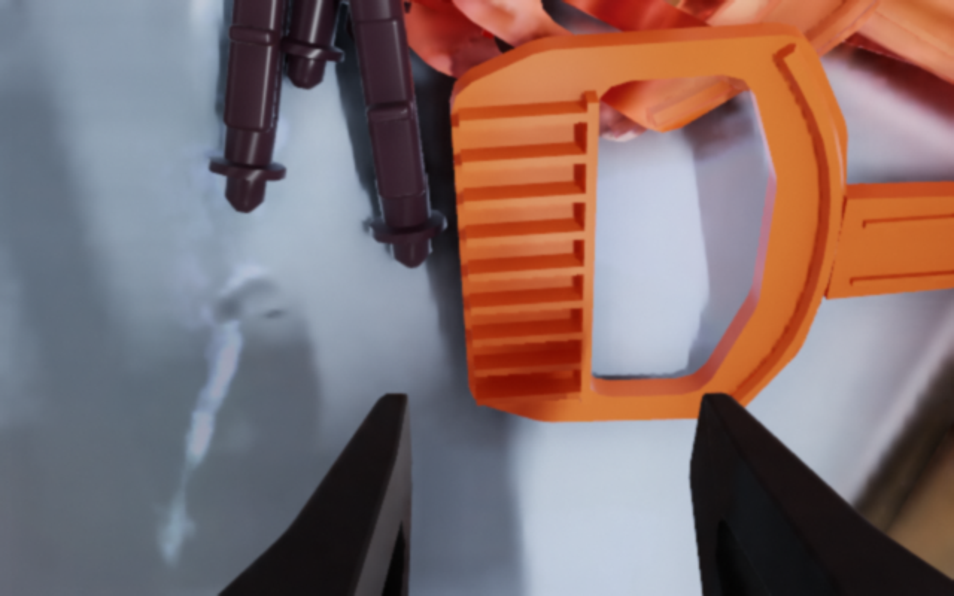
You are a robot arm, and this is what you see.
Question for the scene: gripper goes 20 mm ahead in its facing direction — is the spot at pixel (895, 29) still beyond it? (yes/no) Yes
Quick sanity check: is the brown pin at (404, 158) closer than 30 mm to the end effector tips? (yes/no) No
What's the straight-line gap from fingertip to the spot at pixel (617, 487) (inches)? 2.4 in
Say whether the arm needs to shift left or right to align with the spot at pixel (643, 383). Right
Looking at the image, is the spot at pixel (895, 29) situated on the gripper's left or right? Right
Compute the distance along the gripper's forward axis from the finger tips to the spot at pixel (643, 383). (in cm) 3.8 cm
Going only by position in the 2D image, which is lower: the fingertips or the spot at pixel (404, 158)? The fingertips
